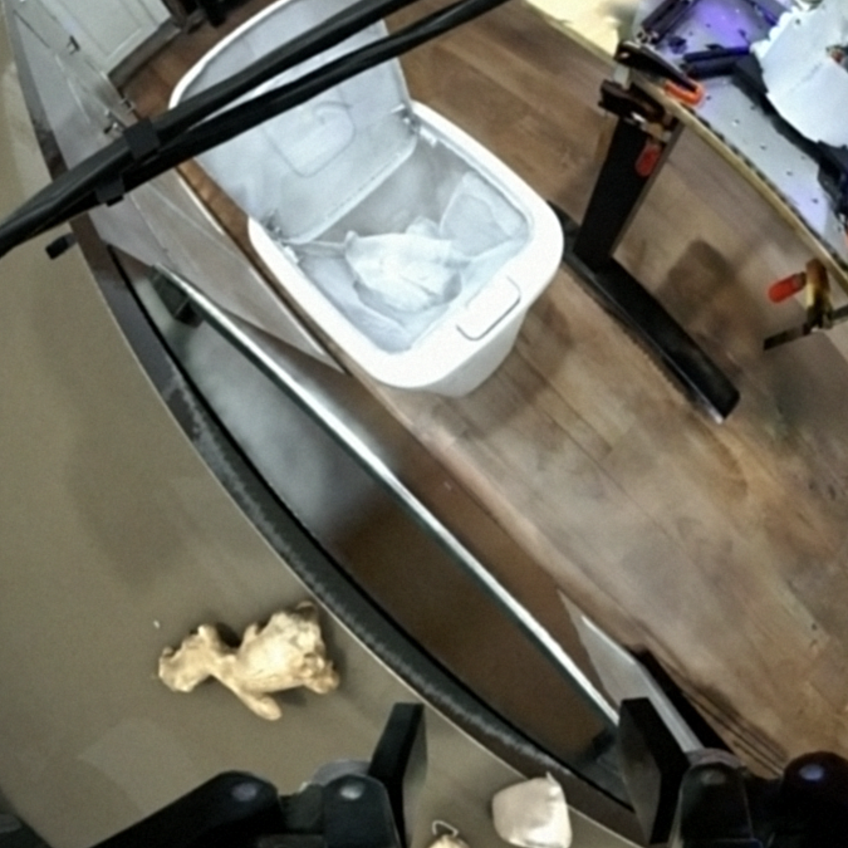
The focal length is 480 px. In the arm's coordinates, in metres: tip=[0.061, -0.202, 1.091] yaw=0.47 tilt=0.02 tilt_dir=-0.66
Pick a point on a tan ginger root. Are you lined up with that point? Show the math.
Tan ginger root: at (270, 662)
Spot straight below the gripper: (495, 484)
Offset right in the image ≈ -0.100 m
Offset up in the image ≈ -0.015 m
Image right, in the arm's axes = (cos(yaw), sin(yaw)) = (cos(0.47), sin(0.47)) = (0.892, 0.453)
Image up, in the arm's axes = (-sin(yaw), cos(yaw)) = (-0.453, 0.892)
Move = offset right × image right + offset up × image up = -0.100 × (0.892, 0.453) + (-0.015) × (-0.453, 0.892) = (-0.082, -0.059) m
Target = tip + move = (0.061, -0.202) + (-0.082, -0.059) = (-0.021, -0.261) m
Length of the move = √((-0.082)² + (-0.059)²) = 0.101 m
Lined up (within 0.02 m)? 0.101 ≥ 0.02, so no
